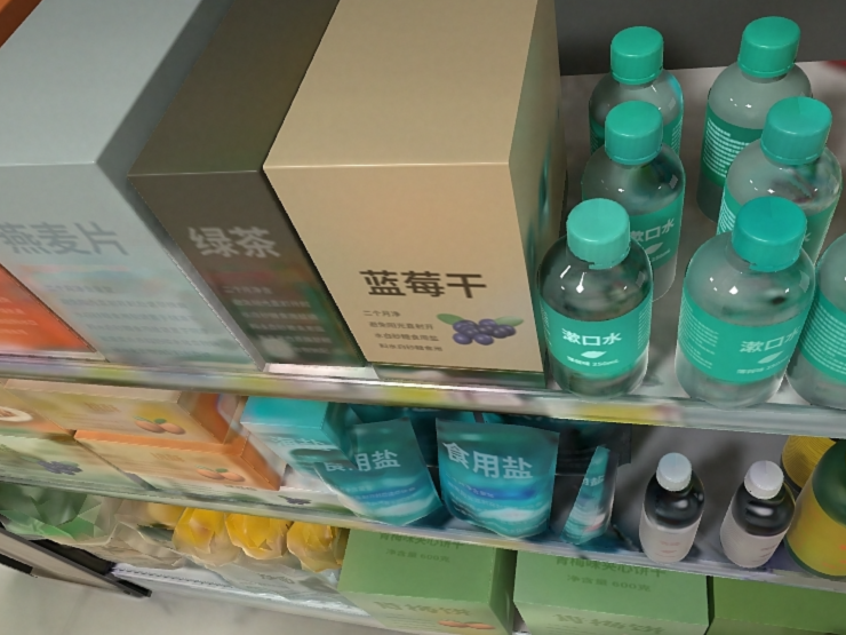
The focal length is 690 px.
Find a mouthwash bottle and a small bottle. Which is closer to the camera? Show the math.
Mouthwash bottle: pixel (601, 264), depth ≈ 37.3 cm
Small bottle: pixel (766, 512), depth ≈ 61.1 cm
Depths: 37.3 < 61.1
Closer to the camera: mouthwash bottle
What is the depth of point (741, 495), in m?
0.632
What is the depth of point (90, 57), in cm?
43.1
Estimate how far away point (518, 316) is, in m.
0.412
